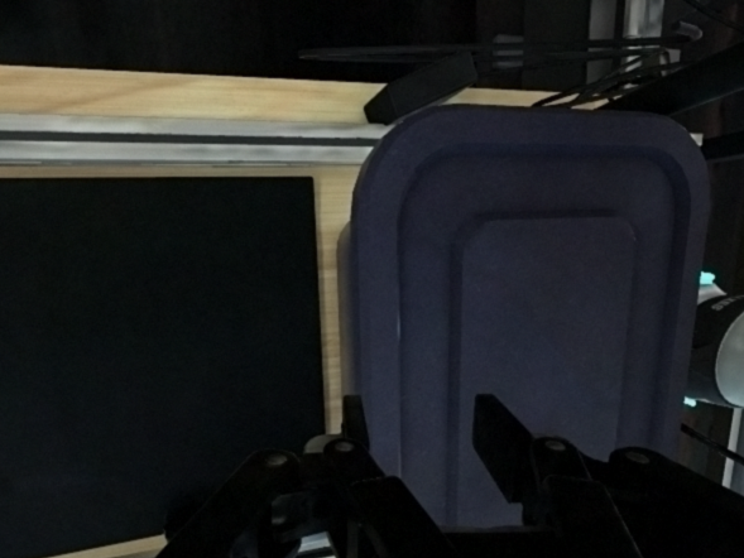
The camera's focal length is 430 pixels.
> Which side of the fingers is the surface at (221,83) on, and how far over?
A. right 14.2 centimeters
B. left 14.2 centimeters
B. left 14.2 centimeters
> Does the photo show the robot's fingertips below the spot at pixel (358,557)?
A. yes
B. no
B. no
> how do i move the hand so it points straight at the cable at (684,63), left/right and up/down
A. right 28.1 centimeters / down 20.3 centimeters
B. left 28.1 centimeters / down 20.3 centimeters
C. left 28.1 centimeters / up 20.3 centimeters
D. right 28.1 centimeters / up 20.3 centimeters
D. right 28.1 centimeters / up 20.3 centimeters
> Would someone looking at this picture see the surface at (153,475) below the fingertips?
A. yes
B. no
A. yes
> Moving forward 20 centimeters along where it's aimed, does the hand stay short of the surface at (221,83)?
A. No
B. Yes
B. Yes
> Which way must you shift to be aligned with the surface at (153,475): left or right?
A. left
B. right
A. left
